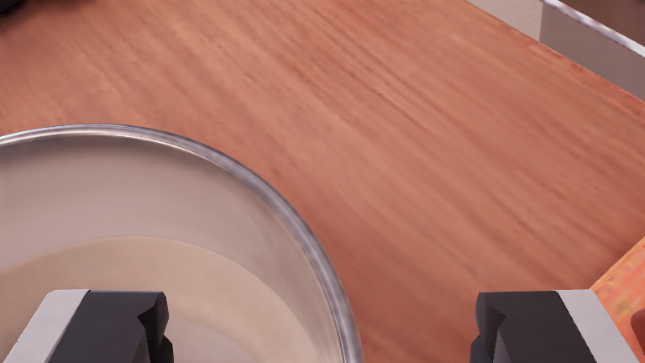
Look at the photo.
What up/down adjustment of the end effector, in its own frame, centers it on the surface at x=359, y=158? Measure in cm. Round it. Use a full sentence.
The gripper's vertical error to the surface at x=359, y=158, expressed in its own frame, is 1 centimetre down.

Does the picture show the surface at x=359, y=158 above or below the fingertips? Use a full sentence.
In the picture, the surface at x=359, y=158 is above the fingertips.

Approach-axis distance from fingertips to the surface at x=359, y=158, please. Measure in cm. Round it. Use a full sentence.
The forward offset of the surface at x=359, y=158 from the gripper's fingertips along the gripper's pointing direction is 9 centimetres.

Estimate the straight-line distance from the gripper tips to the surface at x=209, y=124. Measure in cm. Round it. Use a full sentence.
The distance separating the surface at x=209, y=124 from the fingertips is 11 centimetres.

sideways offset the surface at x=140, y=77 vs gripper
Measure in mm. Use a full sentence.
The horizontal offset in the image from the tool tip to the surface at x=140, y=77 is 57 millimetres to the left.

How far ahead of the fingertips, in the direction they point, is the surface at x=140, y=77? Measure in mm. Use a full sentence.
Along the gripper's pointing direction, the surface at x=140, y=77 lies ahead of the fingertips by 127 millimetres.

